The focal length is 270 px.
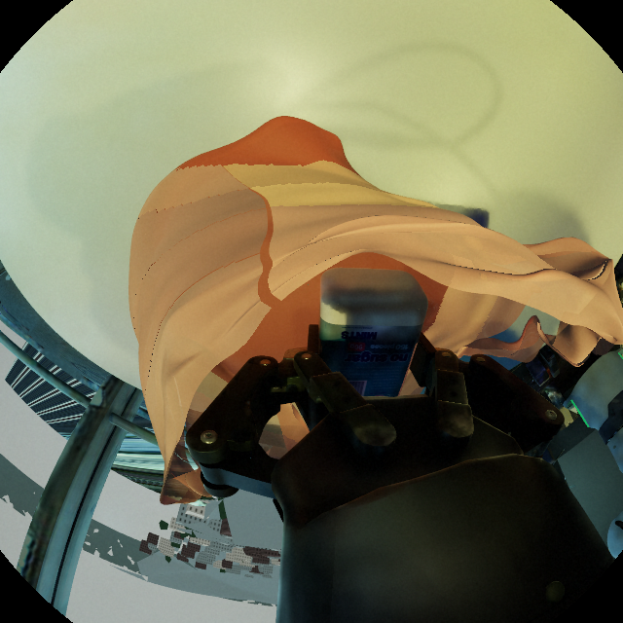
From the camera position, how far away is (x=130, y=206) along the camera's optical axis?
0.172 metres

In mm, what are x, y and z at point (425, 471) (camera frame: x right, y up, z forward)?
(32, -44, 61)

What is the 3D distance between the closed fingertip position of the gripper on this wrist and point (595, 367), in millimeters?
531

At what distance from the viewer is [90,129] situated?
0.131m

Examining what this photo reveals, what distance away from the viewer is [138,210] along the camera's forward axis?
0.174m

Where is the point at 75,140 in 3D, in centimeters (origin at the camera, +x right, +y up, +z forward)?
(-20.1, 14.5, 13.3)

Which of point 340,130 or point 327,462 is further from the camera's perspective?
point 340,130

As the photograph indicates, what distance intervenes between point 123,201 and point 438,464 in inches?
10.00

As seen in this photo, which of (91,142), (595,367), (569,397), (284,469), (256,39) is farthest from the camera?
(569,397)

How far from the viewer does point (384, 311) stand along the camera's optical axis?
0.126m

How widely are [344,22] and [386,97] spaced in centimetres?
6.2

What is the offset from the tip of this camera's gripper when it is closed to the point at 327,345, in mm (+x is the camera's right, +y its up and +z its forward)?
(-24, -1, -30)

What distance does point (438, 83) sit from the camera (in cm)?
11.9

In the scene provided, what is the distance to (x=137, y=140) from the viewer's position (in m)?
0.143

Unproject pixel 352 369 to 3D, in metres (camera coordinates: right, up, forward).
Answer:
(0.023, -0.032, 0.148)

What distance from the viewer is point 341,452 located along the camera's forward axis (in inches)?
2.78

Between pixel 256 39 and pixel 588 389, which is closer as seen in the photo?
pixel 256 39

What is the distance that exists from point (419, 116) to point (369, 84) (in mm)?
38

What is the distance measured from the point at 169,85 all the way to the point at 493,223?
260 millimetres

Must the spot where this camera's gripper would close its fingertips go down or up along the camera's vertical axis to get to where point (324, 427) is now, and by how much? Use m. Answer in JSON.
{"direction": "down", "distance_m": 0.020}

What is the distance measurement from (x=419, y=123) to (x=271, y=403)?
0.618 feet

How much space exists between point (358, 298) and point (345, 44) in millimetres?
163

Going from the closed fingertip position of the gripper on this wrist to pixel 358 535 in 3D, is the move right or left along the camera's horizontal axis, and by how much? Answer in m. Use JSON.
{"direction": "left", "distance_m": 0.025}

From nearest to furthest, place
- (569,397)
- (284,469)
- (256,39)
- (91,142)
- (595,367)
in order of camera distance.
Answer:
1. (284,469)
2. (256,39)
3. (91,142)
4. (595,367)
5. (569,397)

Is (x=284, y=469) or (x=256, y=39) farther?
(x=256, y=39)

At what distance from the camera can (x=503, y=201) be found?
0.525 feet

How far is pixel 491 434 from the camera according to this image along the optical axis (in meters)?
0.071
